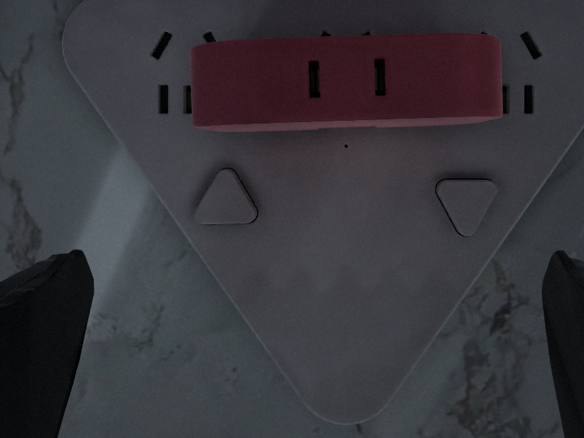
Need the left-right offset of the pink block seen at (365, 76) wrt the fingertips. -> That's 1.0cm to the right.
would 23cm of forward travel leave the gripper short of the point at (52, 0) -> nope
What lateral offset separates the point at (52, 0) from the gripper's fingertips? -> 8.3cm to the left to line up with the point at (52, 0).
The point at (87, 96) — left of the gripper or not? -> yep
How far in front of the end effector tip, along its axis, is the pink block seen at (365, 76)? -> That'd be 3.2cm.
